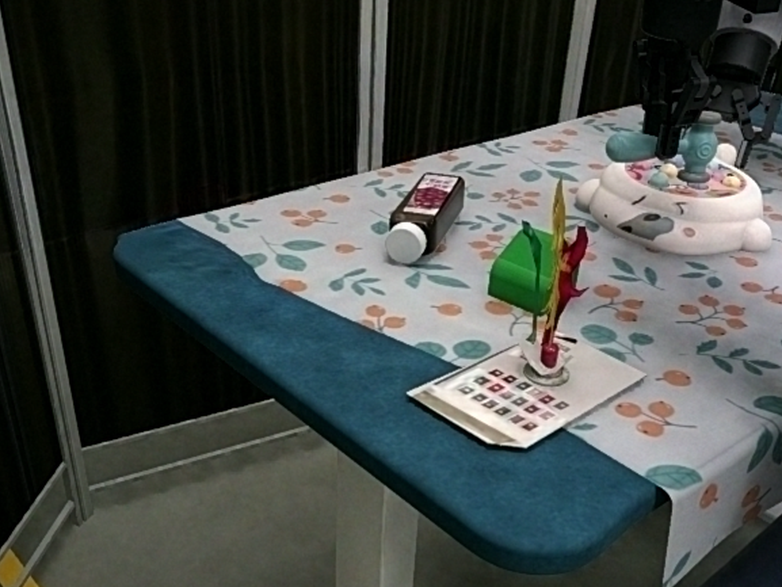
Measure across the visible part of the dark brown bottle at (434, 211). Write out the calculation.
Physical size ≈ 6.1 cm
Endpoints: (409, 191), (452, 225)
Apparent size = √((452 - 409)² + (225 - 191)²) = 55 px
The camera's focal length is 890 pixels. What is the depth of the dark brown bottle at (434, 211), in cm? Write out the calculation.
Distance from the camera = focal length × physical size / apparent size = 890 × 6.1 / 55 = 98.7 cm
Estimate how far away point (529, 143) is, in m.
1.300
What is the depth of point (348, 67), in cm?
148.1
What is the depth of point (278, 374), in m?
0.761
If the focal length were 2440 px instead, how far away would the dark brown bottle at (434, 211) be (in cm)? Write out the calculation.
Distance from the camera = focal length × physical size / apparent size = 2440 × 6.1 / 55 = 270.6 cm
